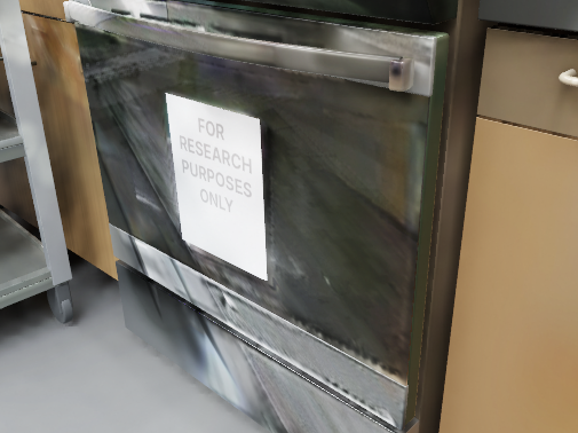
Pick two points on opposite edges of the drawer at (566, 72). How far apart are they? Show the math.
Actual size ≈ 10.2 cm
Edges: (559, 132), (572, 35)
Size in the image = √((572 - 559)² + (132 - 35)²) = 98 px
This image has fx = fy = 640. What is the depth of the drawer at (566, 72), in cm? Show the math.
Distance from the camera = focal length · actual size / size in the image = 640 · 10.2 / 98 = 66.6 cm
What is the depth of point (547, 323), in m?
0.794
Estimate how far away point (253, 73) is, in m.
0.899
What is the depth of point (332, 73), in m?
0.753
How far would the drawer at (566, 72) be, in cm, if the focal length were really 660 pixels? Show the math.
Distance from the camera = focal length · actual size / size in the image = 660 · 10.2 / 98 = 68.7 cm
